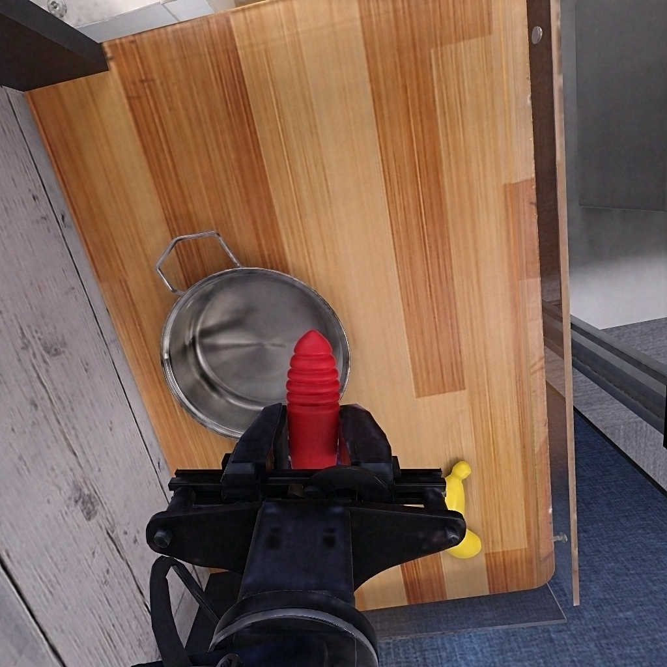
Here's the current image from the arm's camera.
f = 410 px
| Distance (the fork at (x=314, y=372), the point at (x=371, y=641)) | 10cm |
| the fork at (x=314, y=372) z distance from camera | 18cm |
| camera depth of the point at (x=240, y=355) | 25cm |
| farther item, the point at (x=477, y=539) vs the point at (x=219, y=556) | the point at (x=477, y=539) |
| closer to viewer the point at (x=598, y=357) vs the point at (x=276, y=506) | the point at (x=276, y=506) |
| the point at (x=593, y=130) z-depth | 48cm |
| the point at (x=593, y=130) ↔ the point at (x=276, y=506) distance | 56cm |
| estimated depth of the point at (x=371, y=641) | 9cm |
